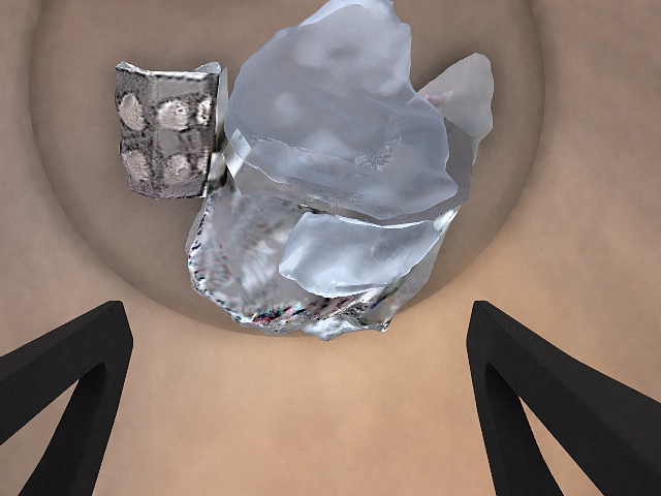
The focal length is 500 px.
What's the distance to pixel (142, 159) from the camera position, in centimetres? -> Approx. 16.1 centimetres
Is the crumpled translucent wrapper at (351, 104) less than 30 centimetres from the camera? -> Yes
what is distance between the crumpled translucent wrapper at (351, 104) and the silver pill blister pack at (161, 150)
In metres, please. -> Approx. 0.063 metres
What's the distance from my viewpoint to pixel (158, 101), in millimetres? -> Approx. 152 millimetres
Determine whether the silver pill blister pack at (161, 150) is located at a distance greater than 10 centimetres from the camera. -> Yes
